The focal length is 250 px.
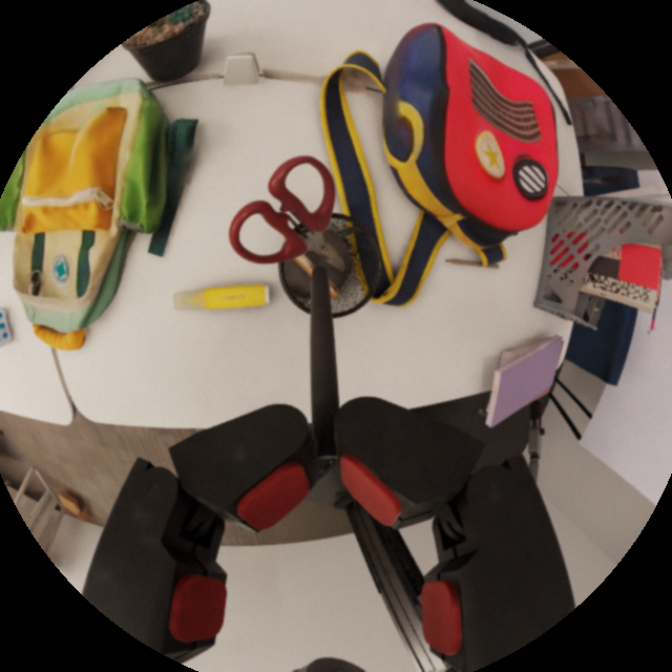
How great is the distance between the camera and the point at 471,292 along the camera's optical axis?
0.37m

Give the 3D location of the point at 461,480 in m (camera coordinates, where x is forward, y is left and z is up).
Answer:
(0.063, -0.040, -0.046)

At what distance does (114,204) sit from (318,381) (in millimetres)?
295

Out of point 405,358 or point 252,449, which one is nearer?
point 252,449

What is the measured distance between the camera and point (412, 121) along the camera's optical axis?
180 millimetres

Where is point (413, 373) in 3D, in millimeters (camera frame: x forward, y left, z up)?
(382, -123, -59)

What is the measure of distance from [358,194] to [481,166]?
149 millimetres

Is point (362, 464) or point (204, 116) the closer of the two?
point (362, 464)

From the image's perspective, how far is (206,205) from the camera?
0.772 feet

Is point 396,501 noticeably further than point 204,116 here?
No

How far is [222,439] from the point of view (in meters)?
0.08

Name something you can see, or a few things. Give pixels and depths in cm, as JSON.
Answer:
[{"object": "large red scissors", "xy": [275, 189], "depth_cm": 12.1}, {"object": "book", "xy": [603, 280], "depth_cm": 26.1}, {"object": "yellow green small backpack", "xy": [123, 163], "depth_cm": 15.4}, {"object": "grey file rack", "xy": [565, 310], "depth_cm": 34.5}, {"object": "black mesh pen holder", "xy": [337, 277], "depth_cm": 30.1}]

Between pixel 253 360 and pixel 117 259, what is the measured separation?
0.730 feet

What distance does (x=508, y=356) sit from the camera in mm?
420

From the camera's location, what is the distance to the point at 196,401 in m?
0.30

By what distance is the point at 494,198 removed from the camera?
219 mm

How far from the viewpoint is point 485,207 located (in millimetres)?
227

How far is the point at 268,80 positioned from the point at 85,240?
1.011 ft
